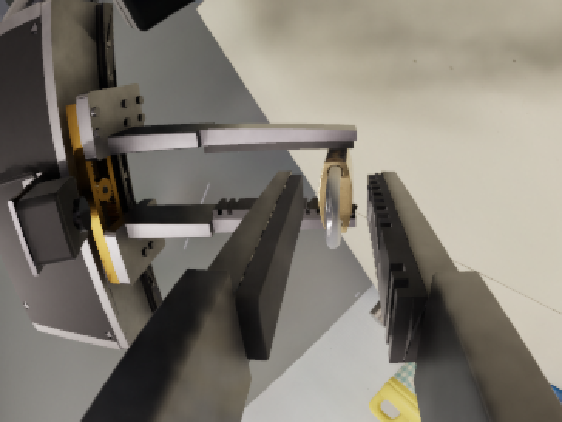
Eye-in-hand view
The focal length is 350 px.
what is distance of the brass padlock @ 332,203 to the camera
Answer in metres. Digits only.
0.088

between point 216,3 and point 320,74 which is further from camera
point 216,3

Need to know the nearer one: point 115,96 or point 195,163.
point 115,96

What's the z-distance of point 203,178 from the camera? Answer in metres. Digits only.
1.346

